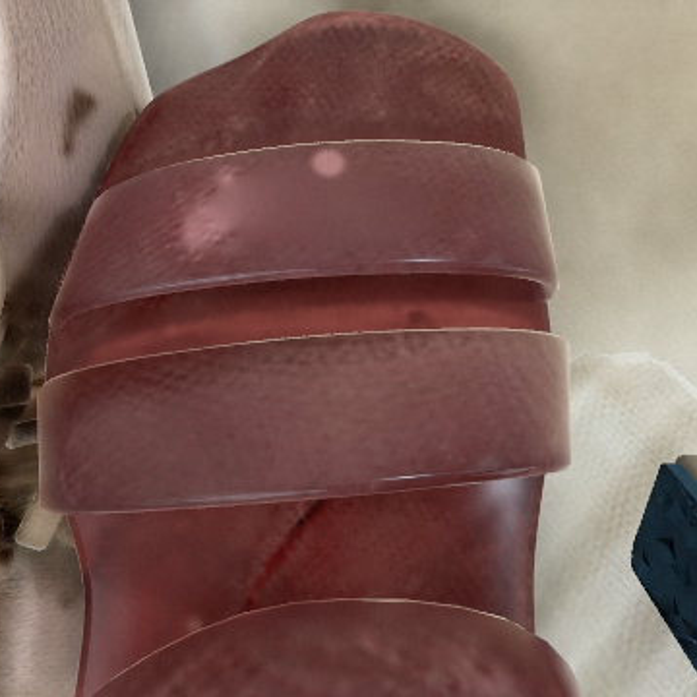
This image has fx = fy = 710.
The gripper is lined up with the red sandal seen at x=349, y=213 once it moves 0.007 m right and 0.039 m up.
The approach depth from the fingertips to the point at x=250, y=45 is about 0.087 m.
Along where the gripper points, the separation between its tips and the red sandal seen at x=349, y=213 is 0.012 m.
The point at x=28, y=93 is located 0.072 m from the end effector's fingertips.
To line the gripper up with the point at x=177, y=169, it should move 0.016 m left and 0.042 m up.
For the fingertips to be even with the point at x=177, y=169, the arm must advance 0.022 m.
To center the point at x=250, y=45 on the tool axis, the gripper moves 0.007 m left and 0.053 m up.
